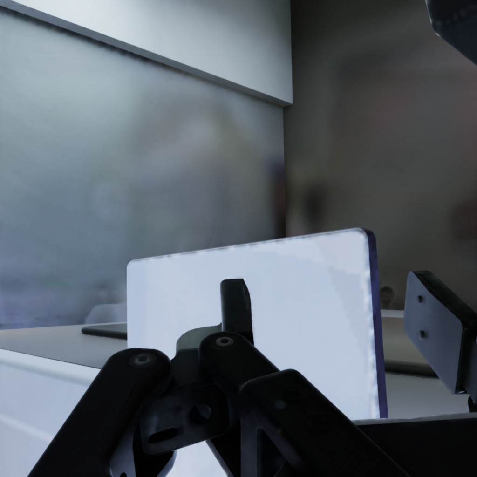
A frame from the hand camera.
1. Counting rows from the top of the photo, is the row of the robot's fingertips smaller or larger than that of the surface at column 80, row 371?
The row number is smaller for the robot's fingertips.
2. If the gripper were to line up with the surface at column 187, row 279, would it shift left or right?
Left!
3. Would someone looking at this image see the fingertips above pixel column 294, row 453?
Yes.
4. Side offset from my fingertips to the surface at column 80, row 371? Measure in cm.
Roughly 12.2 centimetres left.
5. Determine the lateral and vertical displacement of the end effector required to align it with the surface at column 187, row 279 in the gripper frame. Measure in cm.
Go 4.6 centimetres left and 3.0 centimetres down.
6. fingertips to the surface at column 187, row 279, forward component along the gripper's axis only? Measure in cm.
Still 9.1 centimetres.
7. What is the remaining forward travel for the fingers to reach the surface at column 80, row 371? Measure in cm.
16.5 centimetres forward.
